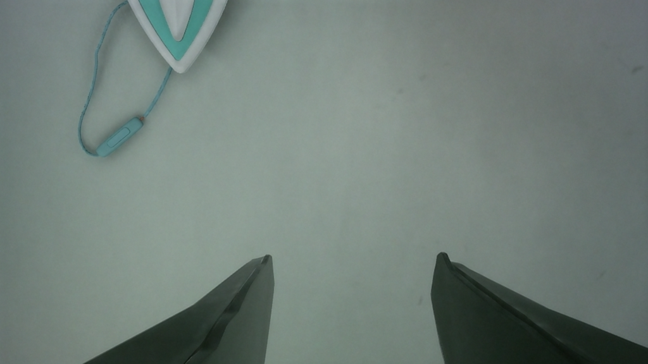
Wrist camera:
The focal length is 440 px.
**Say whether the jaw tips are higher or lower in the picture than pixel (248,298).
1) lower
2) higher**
2

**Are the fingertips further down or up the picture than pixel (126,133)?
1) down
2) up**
1

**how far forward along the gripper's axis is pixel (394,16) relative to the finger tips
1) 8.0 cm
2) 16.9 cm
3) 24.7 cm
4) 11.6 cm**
2

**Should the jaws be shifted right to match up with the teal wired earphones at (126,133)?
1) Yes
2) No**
2

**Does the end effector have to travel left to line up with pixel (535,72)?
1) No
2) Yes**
1

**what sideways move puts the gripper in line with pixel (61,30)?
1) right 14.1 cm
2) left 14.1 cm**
2

